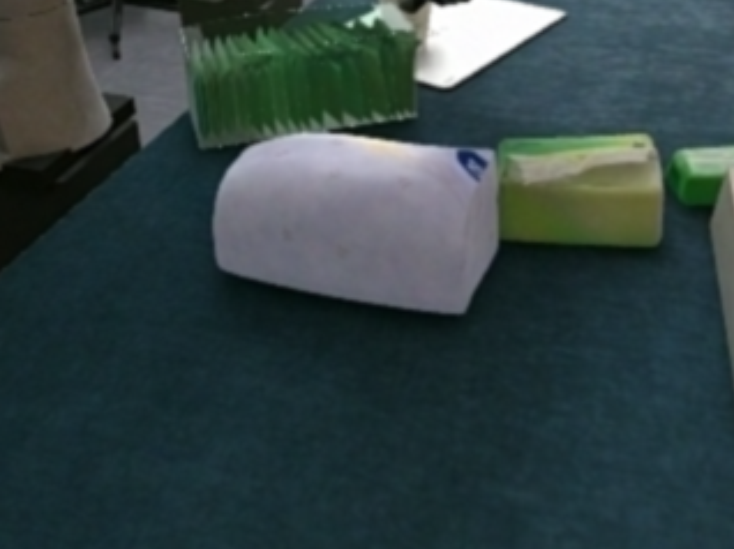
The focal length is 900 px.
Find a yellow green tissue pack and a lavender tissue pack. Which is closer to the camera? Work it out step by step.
Yellow green tissue pack: at (612, 206), depth ≈ 72.1 cm
Lavender tissue pack: at (342, 185), depth ≈ 64.9 cm
Depths: 64.9 < 72.1
Closer to the camera: lavender tissue pack
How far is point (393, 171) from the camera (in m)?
0.65
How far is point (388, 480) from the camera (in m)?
0.54
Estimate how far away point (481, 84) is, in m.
1.03
